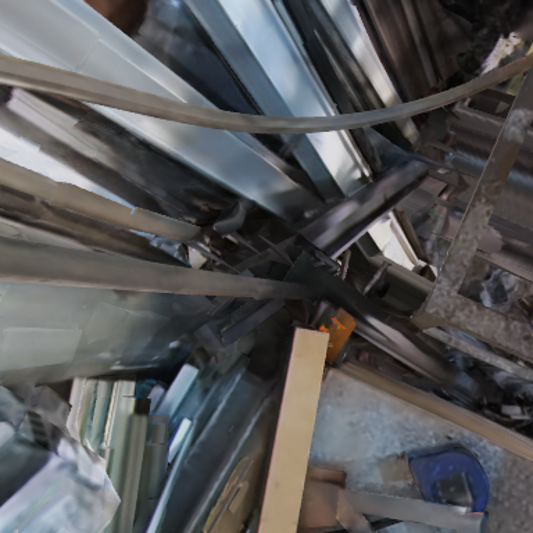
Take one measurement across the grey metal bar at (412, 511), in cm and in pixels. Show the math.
Real size ≈ 14.4 cm
Edge pixels: (349, 503), (487, 522)
Size in the image = √((487 − 349)² + (522 − 503)²) = 139 px
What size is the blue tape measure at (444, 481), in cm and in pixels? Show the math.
Real size ≈ 7.4 cm
Edge pixels: (418, 487), (485, 472)
Size in the image = √((485 − 418)² + (487 − 472)²) = 69 px
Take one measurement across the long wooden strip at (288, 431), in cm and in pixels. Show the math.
Real size ≈ 4.2 cm
Edge pixels: (276, 429), (312, 435)
Size in the image = √((312 − 276)² + (435 − 429)²) = 36 px
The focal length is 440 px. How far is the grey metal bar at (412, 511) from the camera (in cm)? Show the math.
Depth = focal length × real size ÷ size in the image = 440 × 14.4 ÷ 139 = 45.6 cm
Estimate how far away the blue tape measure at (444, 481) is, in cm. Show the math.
Depth = focal length × real size ÷ size in the image = 440 × 7.4 ÷ 69 = 47.2 cm
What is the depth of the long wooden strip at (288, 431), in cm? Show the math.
Depth = focal length × real size ÷ size in the image = 440 × 4.2 ÷ 36 = 51.3 cm
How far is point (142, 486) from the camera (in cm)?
48.6
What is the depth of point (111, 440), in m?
0.473
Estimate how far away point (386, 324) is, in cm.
72.2
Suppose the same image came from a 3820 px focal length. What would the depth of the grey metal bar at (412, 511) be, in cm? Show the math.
Depth = focal length × real size ÷ size in the image = 3820 × 14.4 ÷ 139 = 395.7 cm
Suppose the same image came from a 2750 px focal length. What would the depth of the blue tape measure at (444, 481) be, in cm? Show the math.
Depth = focal length × real size ÷ size in the image = 2750 × 7.4 ÷ 69 = 294.9 cm
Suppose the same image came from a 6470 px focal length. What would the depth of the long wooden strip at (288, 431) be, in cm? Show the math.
Depth = focal length × real size ÷ size in the image = 6470 × 4.2 ÷ 36 = 754.8 cm
